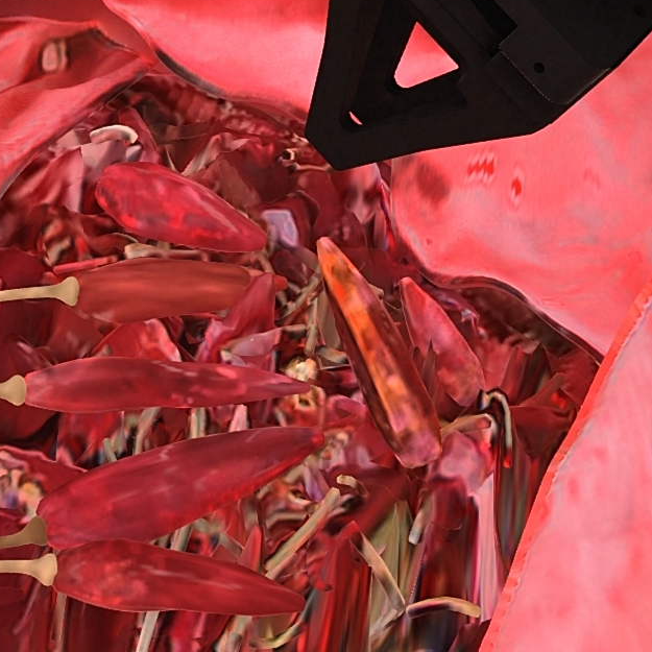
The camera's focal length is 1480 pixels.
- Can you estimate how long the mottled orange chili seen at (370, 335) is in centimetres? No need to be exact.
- roughly 9 cm
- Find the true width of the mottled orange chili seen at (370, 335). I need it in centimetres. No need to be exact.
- roughly 2 cm
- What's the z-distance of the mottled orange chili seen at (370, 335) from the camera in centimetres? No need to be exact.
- roughly 53 cm
